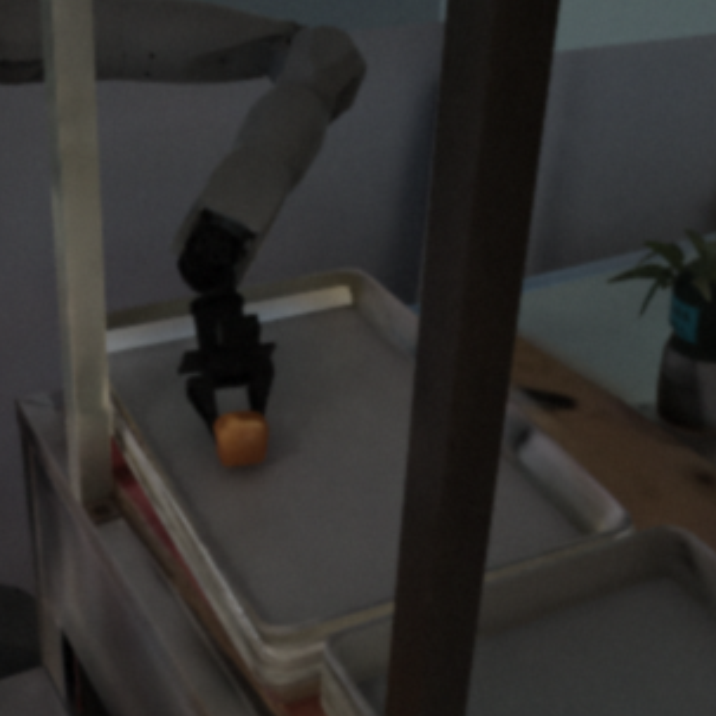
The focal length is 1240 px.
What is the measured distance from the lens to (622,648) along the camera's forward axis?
44.98 inches

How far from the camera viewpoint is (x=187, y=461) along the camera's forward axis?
135.6 centimetres

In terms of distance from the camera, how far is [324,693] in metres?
1.074

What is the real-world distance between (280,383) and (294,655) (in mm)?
478

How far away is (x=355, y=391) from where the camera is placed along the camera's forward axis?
1.501 metres

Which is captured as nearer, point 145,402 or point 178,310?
point 145,402

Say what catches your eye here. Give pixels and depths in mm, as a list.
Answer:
- golden loaf (239, 440): 1318 mm

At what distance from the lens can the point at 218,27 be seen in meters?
1.629

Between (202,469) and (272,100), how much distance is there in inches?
19.91

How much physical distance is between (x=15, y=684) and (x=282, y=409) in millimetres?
533

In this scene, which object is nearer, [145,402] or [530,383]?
[145,402]

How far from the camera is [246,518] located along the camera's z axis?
4.185 ft

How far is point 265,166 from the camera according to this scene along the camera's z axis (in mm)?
1485

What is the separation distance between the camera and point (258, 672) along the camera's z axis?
110.4 cm

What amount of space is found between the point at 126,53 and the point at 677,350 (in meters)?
0.795

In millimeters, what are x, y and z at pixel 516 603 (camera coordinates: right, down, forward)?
(147, 228, 1161)

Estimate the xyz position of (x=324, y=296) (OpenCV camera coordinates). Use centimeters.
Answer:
(-4.5, -8.3, 167.2)
